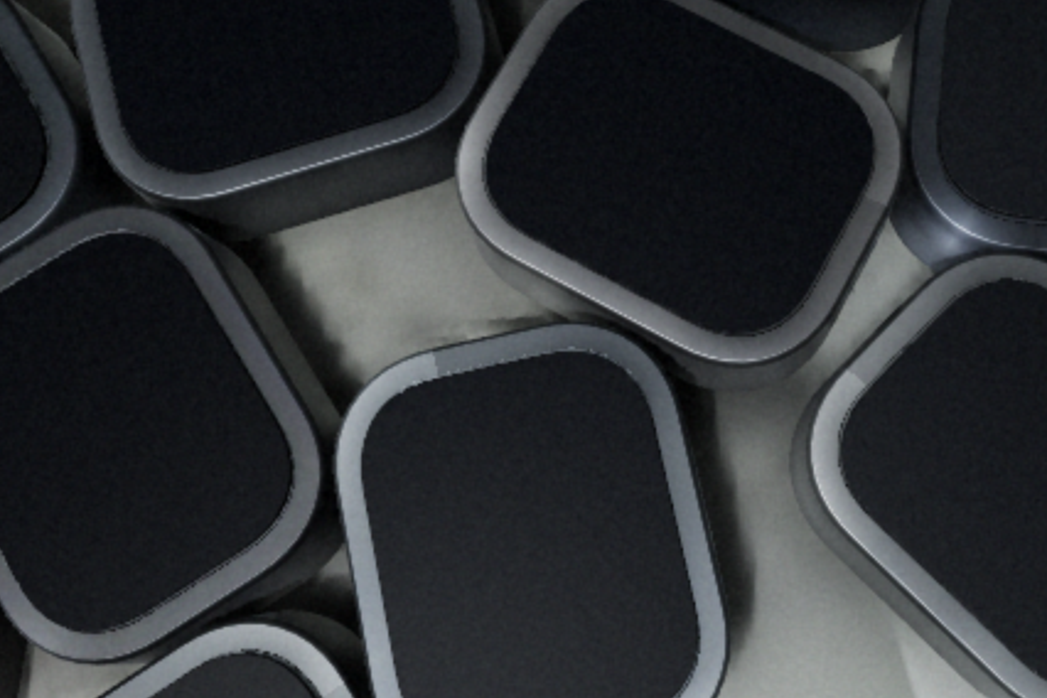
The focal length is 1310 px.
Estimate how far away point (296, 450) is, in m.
0.186
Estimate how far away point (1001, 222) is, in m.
0.189
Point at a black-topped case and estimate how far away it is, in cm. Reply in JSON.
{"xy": [581, 537], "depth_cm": 18.1}
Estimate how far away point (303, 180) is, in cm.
19.7
